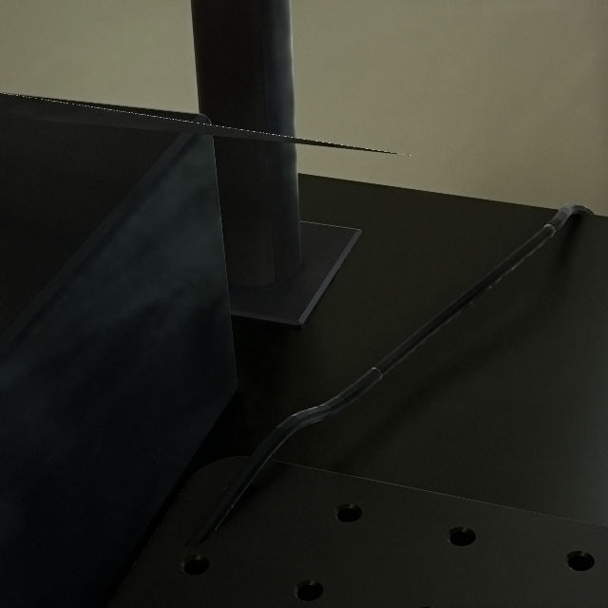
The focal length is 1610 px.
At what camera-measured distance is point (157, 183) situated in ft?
1.14

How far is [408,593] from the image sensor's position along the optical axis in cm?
32.9

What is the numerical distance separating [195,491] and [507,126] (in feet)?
1.67

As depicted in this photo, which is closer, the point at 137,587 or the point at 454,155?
the point at 137,587

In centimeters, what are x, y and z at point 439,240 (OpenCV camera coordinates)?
(3.9, -1.8, 46.9)

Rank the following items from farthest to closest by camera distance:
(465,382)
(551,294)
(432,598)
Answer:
(551,294)
(465,382)
(432,598)

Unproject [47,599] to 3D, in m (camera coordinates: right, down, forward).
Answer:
(-0.052, 0.060, 0.324)

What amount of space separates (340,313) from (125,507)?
106 millimetres

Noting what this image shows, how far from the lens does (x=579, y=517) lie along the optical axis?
14.39 inches

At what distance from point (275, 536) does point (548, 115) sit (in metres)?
0.52

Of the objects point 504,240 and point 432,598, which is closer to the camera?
point 432,598

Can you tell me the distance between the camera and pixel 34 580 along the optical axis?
31.8cm

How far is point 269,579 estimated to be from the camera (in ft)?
1.09

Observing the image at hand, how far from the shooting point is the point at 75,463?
32.8cm

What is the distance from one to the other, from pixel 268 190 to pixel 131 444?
0.11 metres

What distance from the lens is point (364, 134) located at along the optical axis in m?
0.86

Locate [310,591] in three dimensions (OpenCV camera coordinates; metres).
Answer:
(0.001, 0.060, 0.334)

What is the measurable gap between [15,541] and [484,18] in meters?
0.55

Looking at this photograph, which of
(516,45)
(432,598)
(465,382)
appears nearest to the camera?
(432,598)

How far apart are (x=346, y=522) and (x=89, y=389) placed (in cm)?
6.3

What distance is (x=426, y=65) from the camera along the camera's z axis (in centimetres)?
83.0

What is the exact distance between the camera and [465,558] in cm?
33.7

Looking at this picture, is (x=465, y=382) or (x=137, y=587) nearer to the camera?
(x=137, y=587)
